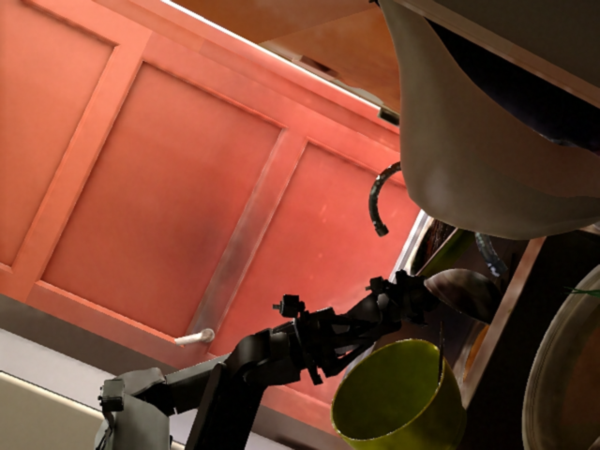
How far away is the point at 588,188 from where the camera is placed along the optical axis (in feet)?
4.401

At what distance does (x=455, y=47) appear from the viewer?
4.592ft

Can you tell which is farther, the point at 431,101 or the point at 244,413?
the point at 244,413

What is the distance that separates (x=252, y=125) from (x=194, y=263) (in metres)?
0.416

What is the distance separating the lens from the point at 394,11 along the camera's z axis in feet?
4.195

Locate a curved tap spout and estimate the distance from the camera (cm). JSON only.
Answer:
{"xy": [374, 190], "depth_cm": 219.8}

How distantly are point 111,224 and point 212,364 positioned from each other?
0.865 metres

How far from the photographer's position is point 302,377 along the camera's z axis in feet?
11.093

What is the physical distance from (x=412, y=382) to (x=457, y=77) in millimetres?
840

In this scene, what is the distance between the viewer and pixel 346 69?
220.8 cm

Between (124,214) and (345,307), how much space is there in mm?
683

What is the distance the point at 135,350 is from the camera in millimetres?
3257

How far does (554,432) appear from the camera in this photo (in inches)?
70.30

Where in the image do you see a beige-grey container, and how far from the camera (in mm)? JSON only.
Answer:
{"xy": [449, 159], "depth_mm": 1269}

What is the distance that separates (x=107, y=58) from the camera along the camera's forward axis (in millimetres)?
3169

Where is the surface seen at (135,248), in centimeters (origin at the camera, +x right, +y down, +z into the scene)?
(-45.1, 6.5, 324.3)

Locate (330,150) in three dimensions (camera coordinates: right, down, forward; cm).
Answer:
(8.5, -20.8, 330.9)

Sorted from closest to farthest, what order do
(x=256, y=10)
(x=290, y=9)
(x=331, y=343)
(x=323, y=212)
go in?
(x=331, y=343) < (x=290, y=9) < (x=256, y=10) < (x=323, y=212)

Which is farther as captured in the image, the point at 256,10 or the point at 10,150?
the point at 10,150
